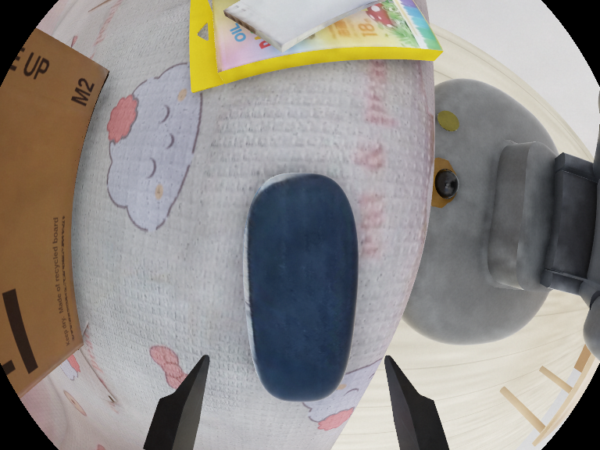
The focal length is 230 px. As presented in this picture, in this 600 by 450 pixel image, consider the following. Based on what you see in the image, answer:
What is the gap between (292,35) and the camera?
109 mm

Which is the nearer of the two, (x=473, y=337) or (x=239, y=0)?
(x=239, y=0)

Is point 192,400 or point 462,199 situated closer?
point 192,400

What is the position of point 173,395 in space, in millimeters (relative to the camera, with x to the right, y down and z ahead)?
(-54, 73, 67)

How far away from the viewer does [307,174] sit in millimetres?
118

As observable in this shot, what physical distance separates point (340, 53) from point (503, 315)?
502 millimetres

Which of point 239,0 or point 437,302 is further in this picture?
point 437,302

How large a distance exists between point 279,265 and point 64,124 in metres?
0.207

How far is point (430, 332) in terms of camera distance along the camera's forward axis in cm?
31.9

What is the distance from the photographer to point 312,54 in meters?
0.121

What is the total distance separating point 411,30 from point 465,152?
232mm

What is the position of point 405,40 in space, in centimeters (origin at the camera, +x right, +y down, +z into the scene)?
(7.7, -13.5, 11.5)

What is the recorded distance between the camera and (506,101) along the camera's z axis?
0.263 m

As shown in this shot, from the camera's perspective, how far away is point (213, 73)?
5.22 inches

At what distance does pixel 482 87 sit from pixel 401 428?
496 mm

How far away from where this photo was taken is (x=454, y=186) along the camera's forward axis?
25.9 centimetres

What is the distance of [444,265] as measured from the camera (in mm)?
286

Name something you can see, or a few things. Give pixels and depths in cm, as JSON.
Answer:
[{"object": "navy oval case", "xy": [291, 249], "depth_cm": 11.3}, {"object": "crayon box", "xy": [403, 32], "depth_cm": 11.4}]
